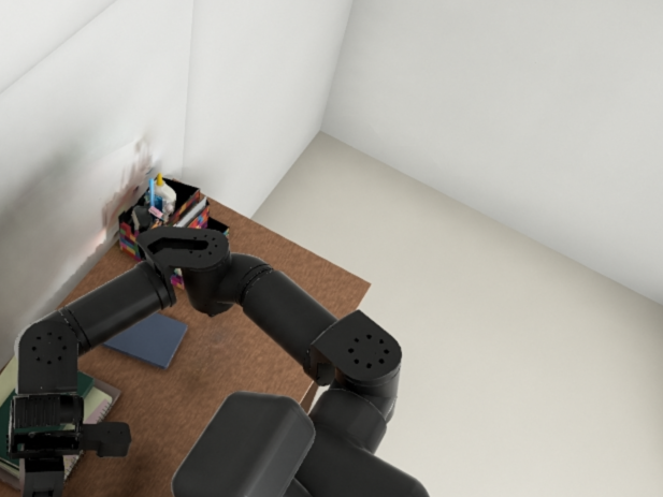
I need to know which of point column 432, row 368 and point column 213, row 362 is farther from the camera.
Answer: Point column 432, row 368.
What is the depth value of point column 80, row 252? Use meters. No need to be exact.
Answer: Approx. 1.6 m.
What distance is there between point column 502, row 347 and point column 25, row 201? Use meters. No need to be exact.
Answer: Approx. 1.7 m.
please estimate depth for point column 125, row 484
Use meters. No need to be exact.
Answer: Approx. 1.4 m.
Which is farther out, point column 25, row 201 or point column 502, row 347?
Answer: Point column 502, row 347.
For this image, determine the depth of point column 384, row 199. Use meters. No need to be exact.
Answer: Approx. 2.9 m.
